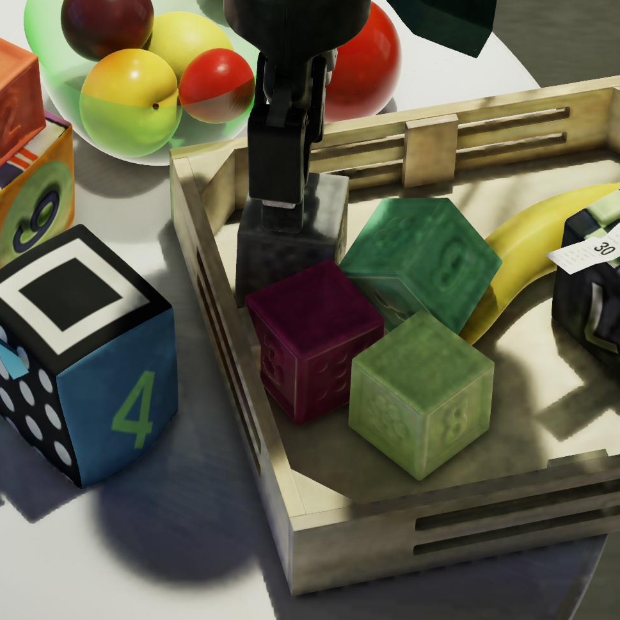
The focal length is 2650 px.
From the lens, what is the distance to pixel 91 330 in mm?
1351

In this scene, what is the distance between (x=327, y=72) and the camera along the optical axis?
141.3 centimetres

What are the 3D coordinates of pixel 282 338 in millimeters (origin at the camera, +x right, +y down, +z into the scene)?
(-14, 15, 1380)

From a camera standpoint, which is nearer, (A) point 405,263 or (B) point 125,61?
(A) point 405,263

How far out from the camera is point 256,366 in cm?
137.4

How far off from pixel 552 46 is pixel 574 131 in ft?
5.600

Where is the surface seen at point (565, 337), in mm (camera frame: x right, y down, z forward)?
(141, 15, 1457)

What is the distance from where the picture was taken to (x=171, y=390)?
140.6 centimetres

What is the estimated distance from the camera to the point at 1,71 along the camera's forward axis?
1.414 meters

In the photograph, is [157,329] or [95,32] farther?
[95,32]

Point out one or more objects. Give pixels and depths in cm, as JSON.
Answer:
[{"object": "dark red toy plum", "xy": [99, 19], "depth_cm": 152.2}, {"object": "large patterned toy cube", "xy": [80, 329], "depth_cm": 135.1}, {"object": "yellow green block", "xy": [418, 391], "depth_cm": 135.9}]

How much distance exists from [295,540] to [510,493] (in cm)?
11.1

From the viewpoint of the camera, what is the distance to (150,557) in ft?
4.447

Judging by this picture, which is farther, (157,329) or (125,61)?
(125,61)

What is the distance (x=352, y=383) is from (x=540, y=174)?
229 mm

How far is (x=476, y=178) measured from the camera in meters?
1.541

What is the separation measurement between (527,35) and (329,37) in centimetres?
195.6

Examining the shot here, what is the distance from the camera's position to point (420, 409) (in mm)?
1348
